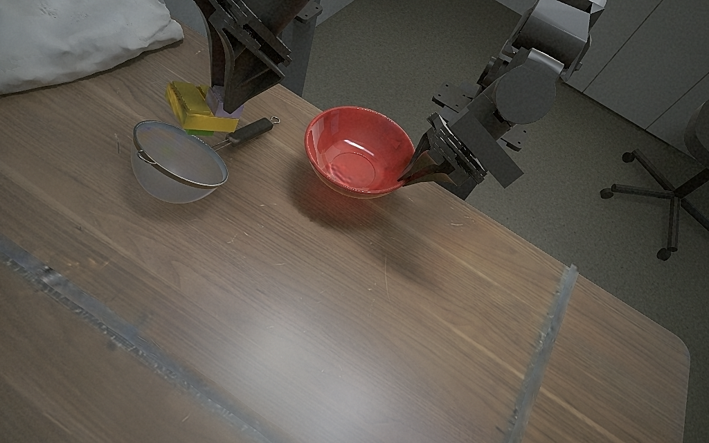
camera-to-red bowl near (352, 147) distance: 69.2 cm
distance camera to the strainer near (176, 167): 63.4 cm
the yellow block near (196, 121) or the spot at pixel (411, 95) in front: The yellow block near (196, 121)
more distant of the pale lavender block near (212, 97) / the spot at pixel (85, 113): The spot at pixel (85, 113)
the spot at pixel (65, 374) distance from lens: 47.3 cm
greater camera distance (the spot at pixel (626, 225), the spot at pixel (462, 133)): The spot at pixel (626, 225)
